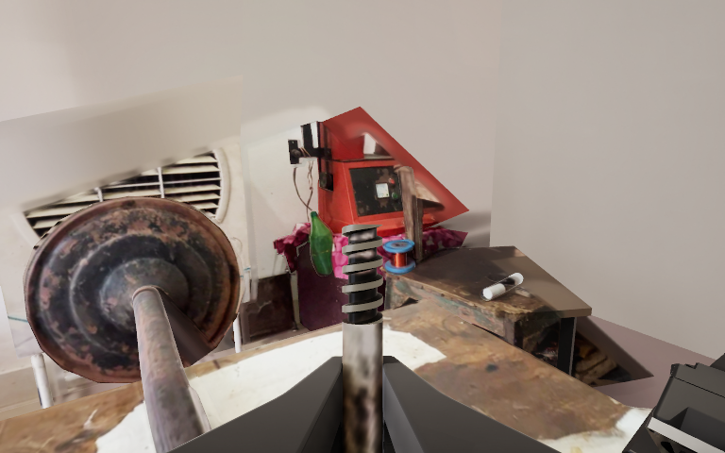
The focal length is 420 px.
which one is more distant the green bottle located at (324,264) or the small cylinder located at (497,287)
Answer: green bottle
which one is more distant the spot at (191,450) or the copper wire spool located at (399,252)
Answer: copper wire spool located at (399,252)
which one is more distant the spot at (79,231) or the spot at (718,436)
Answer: spot at (79,231)
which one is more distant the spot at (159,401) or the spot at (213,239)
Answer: spot at (213,239)
